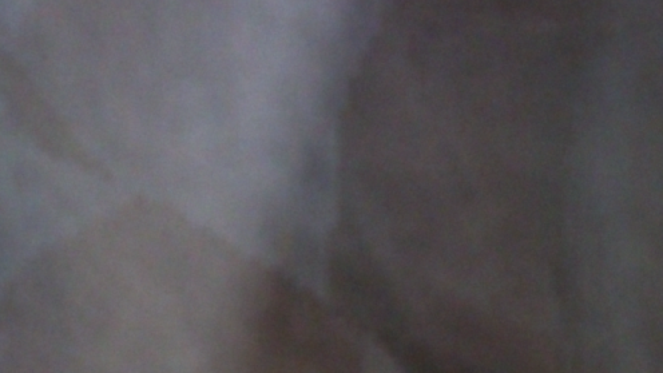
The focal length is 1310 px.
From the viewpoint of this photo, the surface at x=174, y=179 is 39cm away.
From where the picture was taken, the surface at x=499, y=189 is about 34cm away.
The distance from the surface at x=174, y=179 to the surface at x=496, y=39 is 11cm.
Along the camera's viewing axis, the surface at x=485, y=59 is 33cm out.
